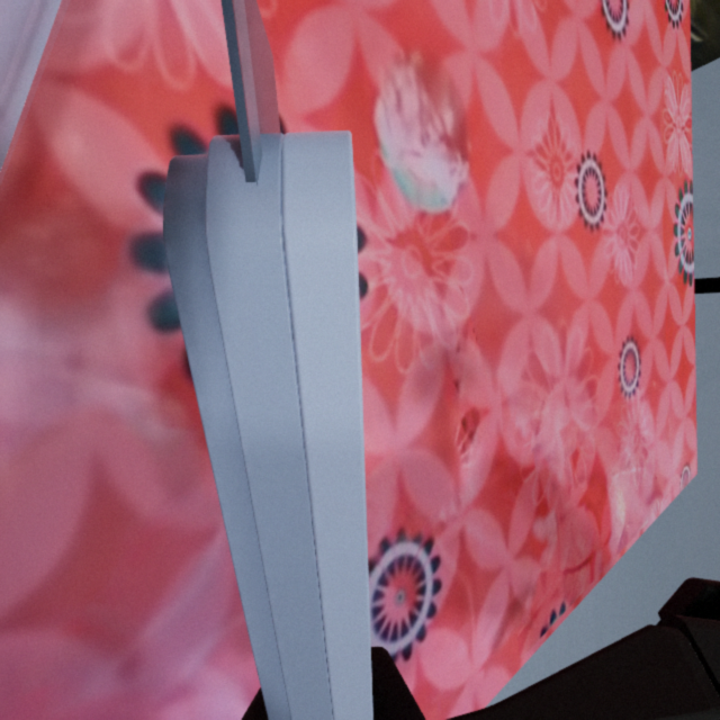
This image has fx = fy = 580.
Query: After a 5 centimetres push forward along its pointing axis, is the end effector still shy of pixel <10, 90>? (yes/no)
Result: No.
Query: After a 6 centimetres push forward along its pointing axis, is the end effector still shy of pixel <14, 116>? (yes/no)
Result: No.
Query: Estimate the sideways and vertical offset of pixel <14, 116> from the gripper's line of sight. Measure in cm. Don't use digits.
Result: Five centimetres to the left / nine centimetres up.
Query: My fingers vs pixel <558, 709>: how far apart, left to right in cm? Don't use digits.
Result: Four centimetres to the right.
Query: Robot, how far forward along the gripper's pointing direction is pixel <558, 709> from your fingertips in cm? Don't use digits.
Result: One centimetre.
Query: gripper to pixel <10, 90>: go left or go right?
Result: Left.
